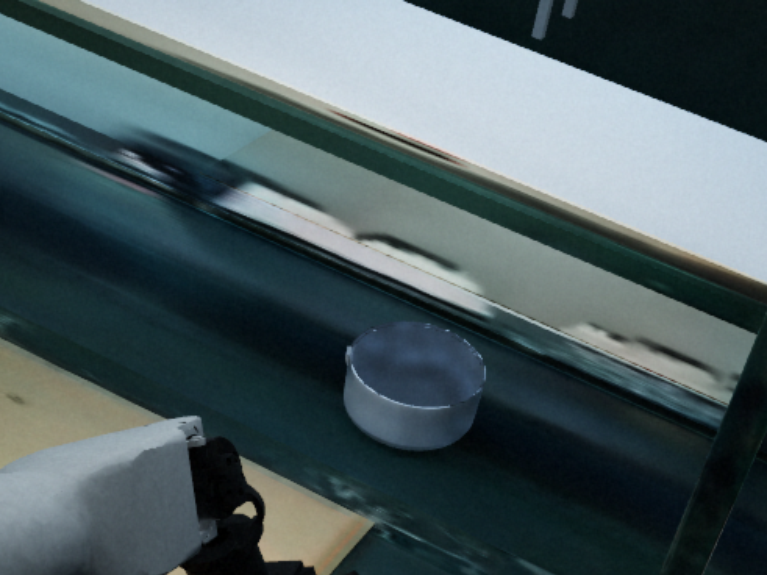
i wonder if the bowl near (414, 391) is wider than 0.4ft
Yes.
